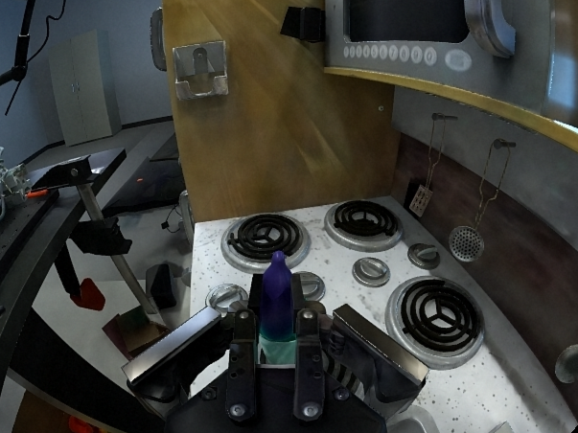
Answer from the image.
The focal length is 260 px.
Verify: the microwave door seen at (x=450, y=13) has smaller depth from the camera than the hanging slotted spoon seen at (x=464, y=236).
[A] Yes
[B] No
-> A
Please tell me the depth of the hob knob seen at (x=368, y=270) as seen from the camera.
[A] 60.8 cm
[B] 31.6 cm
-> B
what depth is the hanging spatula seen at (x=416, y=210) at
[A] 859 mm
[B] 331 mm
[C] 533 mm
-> B
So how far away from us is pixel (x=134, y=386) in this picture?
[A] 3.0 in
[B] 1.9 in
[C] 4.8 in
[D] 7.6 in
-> A
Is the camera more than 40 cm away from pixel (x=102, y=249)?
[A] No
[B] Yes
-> A
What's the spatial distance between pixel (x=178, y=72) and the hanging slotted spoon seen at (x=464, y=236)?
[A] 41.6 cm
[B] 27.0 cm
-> A
